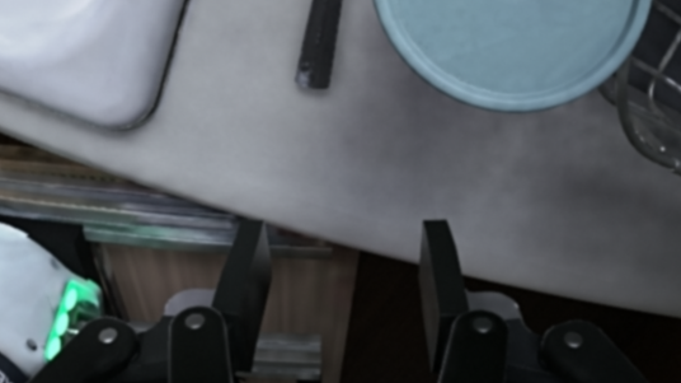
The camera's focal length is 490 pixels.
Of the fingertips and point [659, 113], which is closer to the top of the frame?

point [659, 113]

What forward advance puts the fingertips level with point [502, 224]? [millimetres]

about 171 mm

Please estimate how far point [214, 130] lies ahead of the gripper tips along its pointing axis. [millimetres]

about 145 mm

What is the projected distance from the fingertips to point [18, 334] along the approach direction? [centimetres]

about 9.2 cm

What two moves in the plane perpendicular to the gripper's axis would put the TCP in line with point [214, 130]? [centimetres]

8.3 cm to the left, then 2.5 cm down

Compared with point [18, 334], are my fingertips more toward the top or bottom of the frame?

top

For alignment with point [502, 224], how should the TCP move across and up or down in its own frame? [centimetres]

10.6 cm to the right, then 11.0 cm down

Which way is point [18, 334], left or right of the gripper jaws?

left

